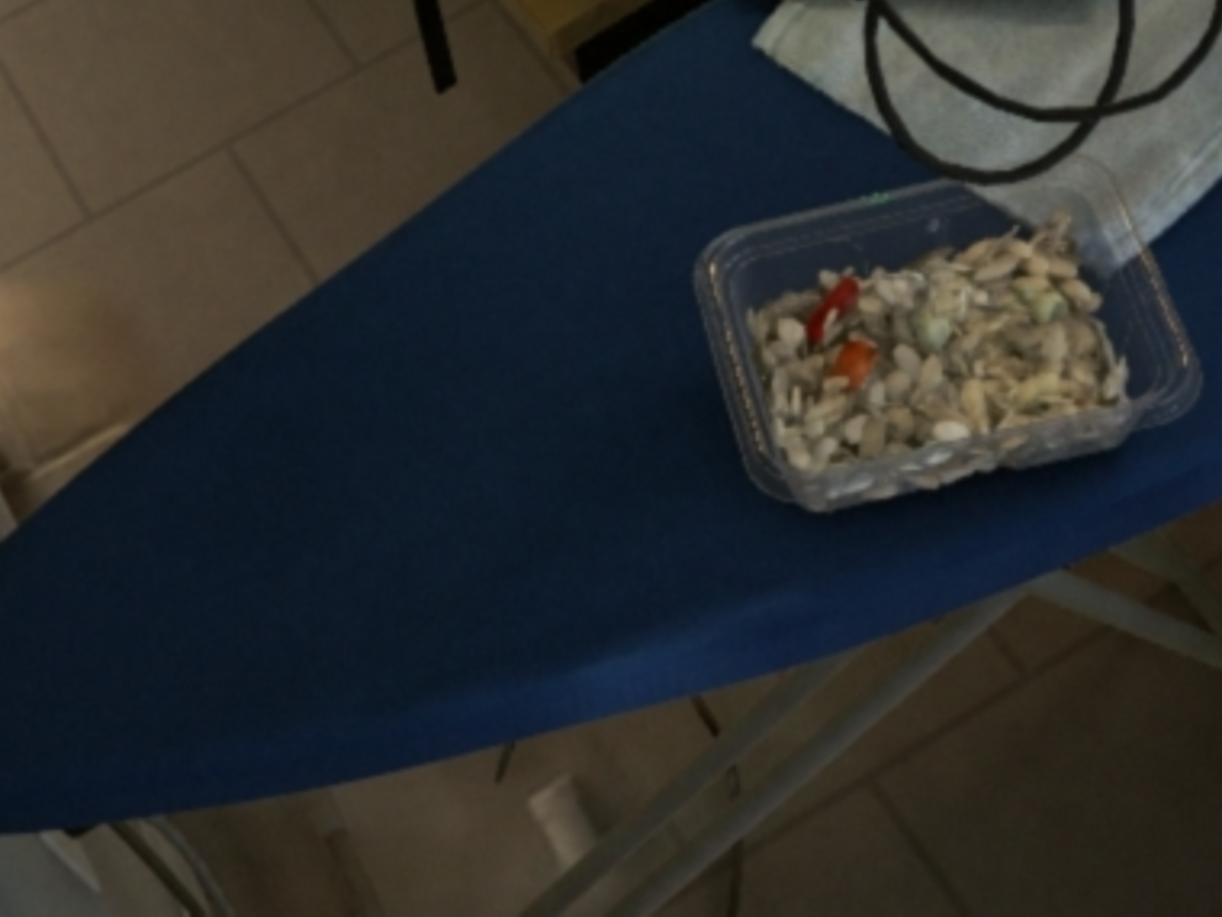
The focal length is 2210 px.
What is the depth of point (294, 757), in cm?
95.9
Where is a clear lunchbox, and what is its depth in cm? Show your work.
Location: (889, 242)
Edge pixels: (722, 385), (1163, 280)
Apparent span = √((1163 - 722)² + (385 - 280)²) = 453 px
Physical span ≈ 18.6 cm
Depth = focal length × physical span / apparent span = 2210 × 18.6 / 453 = 90.7 cm
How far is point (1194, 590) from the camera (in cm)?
182.3
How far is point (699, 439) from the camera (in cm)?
99.4
